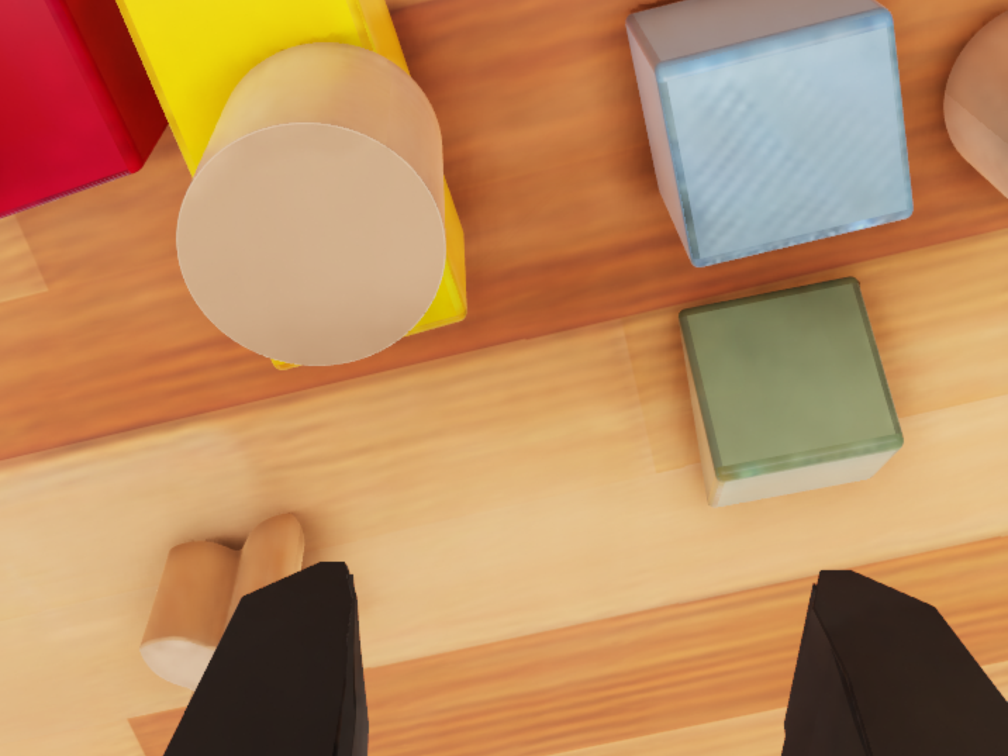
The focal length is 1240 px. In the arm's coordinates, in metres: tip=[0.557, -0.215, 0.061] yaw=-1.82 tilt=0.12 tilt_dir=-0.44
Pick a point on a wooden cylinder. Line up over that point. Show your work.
Wooden cylinder: at (297, 213)
Where the gripper would land: (524, 276)
Error right in the picture ≈ -0.029 m
Error up in the picture ≈ 0.037 m
Picture right, in the arm's axes = (cos(yaw), sin(yaw)) = (cos(-1.82), sin(-1.82)) = (-0.247, -0.969)
Picture up, in the arm's axes = (-sin(yaw), cos(yaw)) = (0.969, -0.247)
Move = error right × picture right + error up × picture up = -0.029 × (-0.247, -0.969) + 0.037 × (0.969, -0.247) = (0.043, 0.019) m
Goal = tip + move = (0.557, -0.215) + (0.043, 0.019) = (0.600, -0.196) m
Length of the move = √(0.043² + 0.019²) = 0.047 m
Lined up already (within 0.02 m)? 0.047 ≥ 0.02, so no
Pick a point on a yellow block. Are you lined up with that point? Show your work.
Yellow block: at (238, 3)
Where the gripper would land: (524, 276)
Error right in the picture ≈ -0.038 m
Error up in the picture ≈ 0.051 m
Picture right, in the arm's axes = (cos(yaw), sin(yaw)) = (cos(-1.82), sin(-1.82)) = (-0.247, -0.969)
Picture up, in the arm's axes = (-sin(yaw), cos(yaw)) = (0.969, -0.247)
Move = error right × picture right + error up × picture up = -0.038 × (-0.247, -0.969) + 0.051 × (0.969, -0.247) = (0.059, 0.024) m
Goal = tip + move = (0.557, -0.215) + (0.059, 0.024) = (0.616, -0.191) m
Length of the move = √(0.059² + 0.024²) = 0.064 m
Lined up (within 0.02 m)? 0.064 ≥ 0.02, so no
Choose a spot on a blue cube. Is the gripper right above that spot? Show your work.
Blue cube: at (790, 131)
Where the gripper would land: (524, 276)
Error right in the picture ≈ 0.031 m
Error up in the picture ≈ 0.035 m
Picture right, in the arm's axes = (cos(yaw), sin(yaw)) = (cos(-1.82), sin(-1.82)) = (-0.247, -0.969)
Picture up, in the arm's axes = (-sin(yaw), cos(yaw)) = (0.969, -0.247)
Move = error right × picture right + error up × picture up = 0.031 × (-0.247, -0.969) + 0.035 × (0.969, -0.247) = (0.026, -0.039) m
Goal = tip + move = (0.557, -0.215) + (0.026, -0.039) = (0.583, -0.254) m
Length of the move = √(0.026² + (-0.039)²) = 0.047 m
Lined up (within 0.02 m)? 0.047 ≥ 0.02, so no
